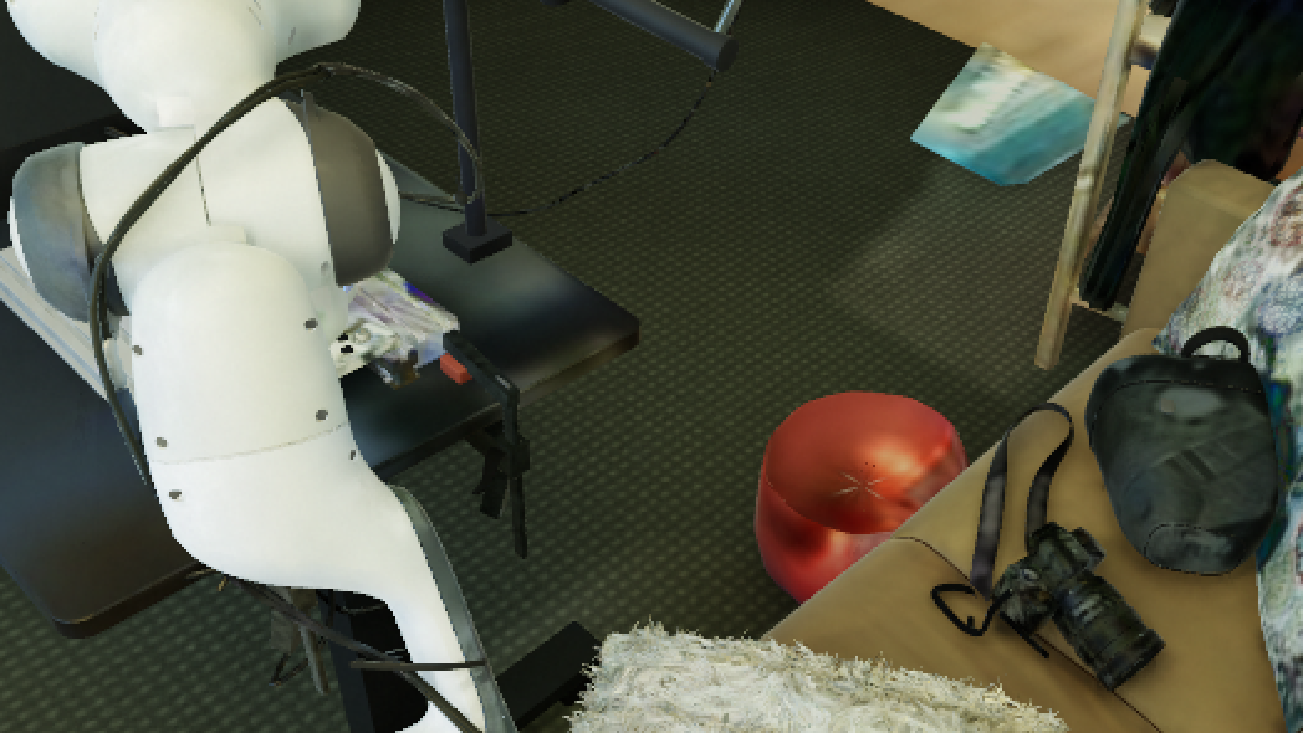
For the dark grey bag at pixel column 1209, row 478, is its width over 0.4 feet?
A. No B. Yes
B

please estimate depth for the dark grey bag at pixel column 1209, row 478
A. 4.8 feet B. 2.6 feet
A

